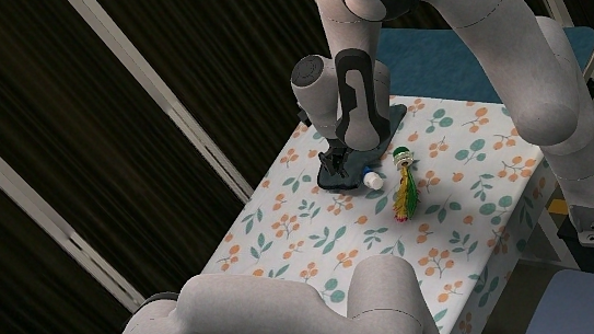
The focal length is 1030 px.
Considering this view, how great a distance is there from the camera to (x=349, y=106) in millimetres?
1806

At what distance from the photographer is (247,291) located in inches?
56.95

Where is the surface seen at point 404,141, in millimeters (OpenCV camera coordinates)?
(238, -56, 2295)

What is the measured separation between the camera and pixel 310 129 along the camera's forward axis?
2504mm

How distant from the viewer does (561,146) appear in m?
1.720

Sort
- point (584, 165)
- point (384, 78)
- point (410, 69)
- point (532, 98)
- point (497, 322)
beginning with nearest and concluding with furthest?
point (532, 98) < point (584, 165) < point (384, 78) < point (410, 69) < point (497, 322)

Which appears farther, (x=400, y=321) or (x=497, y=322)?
(x=497, y=322)

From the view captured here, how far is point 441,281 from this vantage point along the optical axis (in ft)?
6.467

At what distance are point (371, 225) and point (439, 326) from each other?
337 mm

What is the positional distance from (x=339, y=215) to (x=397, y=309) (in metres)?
0.788

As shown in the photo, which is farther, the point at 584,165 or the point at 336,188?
the point at 336,188

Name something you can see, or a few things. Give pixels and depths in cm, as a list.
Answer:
- feathered toy (402,207): 212.1 cm

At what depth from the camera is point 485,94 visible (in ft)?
7.417

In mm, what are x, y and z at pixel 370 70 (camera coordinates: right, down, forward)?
(124, -162, 1743)

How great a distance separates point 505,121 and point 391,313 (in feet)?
2.737

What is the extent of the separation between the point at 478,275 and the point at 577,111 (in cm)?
45.4

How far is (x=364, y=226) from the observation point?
2182 mm

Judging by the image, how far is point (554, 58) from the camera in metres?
1.595
